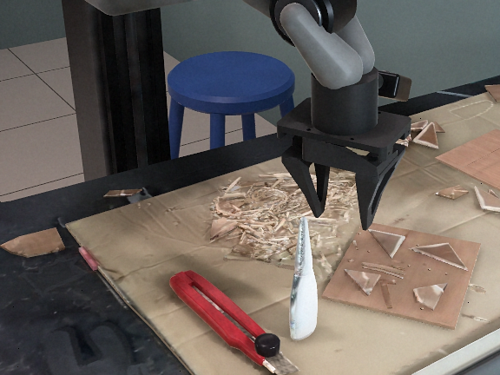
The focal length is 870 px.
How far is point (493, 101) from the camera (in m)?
1.190
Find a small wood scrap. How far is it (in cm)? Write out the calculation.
Location: (39, 246)
Opposite edges: (7, 251), (60, 238)
Size in pixels = sqrt((60 - 7)^2 + (251 - 238)^2) = 55 px
Physical size: about 5.1 cm
Depth = focal length * physical size / size in pixels = 870 * 5.1 / 55 = 80.7 cm
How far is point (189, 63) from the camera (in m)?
2.102
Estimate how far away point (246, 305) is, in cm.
78.4
